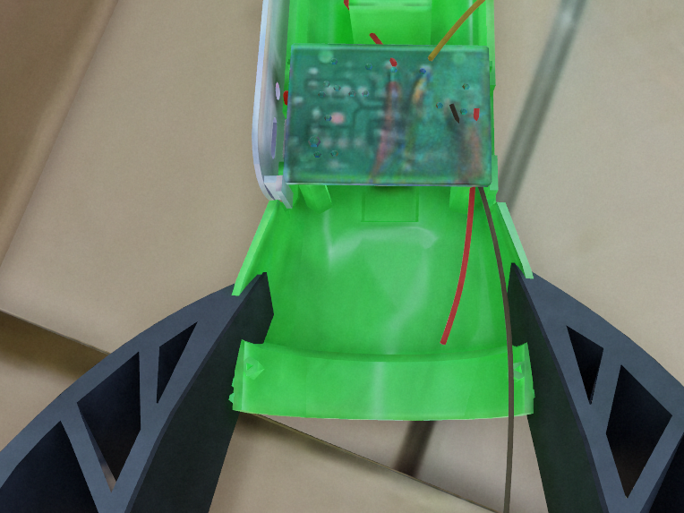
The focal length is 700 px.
the green circuit board near x=338, y=129 L-R distance from jaws	Left 0.8 cm
forward reach from the gripper tips to the yellow wire near x=446, y=36	3.1 cm
lateral gap from the jaws to the yellow wire near x=446, y=36	Right 1.1 cm
the green circuit board near x=338, y=129 forward separation from the jaw tips along the gripper's pointing direction	1.6 cm
